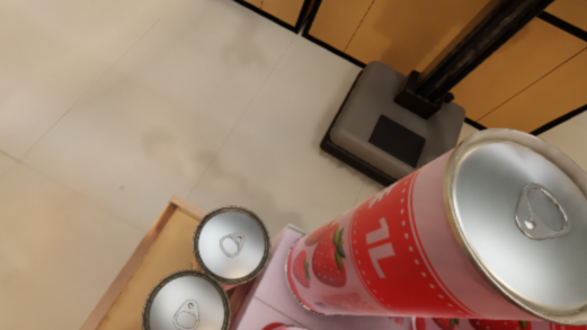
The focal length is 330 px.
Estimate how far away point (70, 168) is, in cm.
121.8
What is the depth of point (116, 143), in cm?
128.7
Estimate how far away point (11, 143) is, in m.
1.220
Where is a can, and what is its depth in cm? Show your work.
Position in the image: (176, 317)
Opposite edges: (142, 317), (230, 317)
Size in pixels = 230 - 142 = 88 px
True size: about 8.0 cm
Distance from the camera = focal length * true size / size in pixels = 330 * 8.0 / 88 = 30.0 cm
